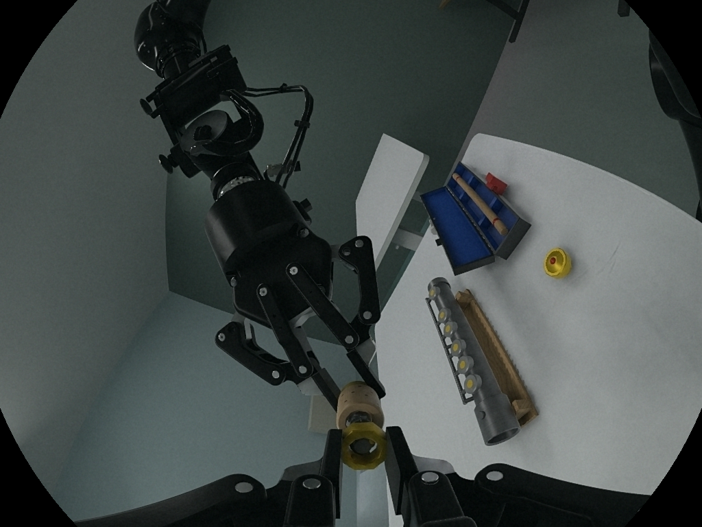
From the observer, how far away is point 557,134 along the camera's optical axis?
1004 millimetres

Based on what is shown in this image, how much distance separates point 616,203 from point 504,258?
17.5cm

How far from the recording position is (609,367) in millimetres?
132

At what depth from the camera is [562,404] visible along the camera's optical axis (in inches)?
6.52

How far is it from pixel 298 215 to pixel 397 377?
457mm

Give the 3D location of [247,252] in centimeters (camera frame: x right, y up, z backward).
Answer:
(-6.9, 0.8, -16.6)

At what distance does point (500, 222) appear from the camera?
318 millimetres

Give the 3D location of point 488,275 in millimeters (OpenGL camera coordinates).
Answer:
(203, -18, -350)

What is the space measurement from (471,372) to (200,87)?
1.404 feet

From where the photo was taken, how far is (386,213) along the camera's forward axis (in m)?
1.035

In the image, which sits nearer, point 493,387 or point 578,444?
point 578,444

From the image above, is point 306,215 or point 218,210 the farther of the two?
point 306,215

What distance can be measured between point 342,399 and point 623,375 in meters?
0.230

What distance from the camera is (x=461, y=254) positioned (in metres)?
0.360

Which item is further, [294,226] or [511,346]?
[511,346]

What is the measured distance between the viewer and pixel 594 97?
713 mm

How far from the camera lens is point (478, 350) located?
27.2 centimetres

